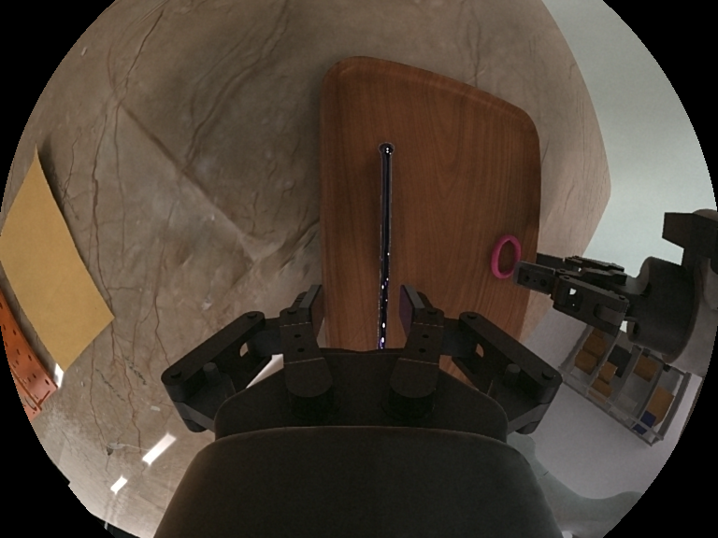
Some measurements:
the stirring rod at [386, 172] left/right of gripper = right
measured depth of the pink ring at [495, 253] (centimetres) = 19.4
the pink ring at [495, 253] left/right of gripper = right
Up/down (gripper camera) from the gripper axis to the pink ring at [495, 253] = up
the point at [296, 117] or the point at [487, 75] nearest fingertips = point at [296, 117]
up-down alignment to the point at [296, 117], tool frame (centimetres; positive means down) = -12.1
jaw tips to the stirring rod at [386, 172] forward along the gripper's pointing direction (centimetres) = 1.3
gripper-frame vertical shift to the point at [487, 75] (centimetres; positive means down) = -20.4
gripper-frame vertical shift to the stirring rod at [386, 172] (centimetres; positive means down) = -7.9
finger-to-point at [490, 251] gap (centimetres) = 12.9
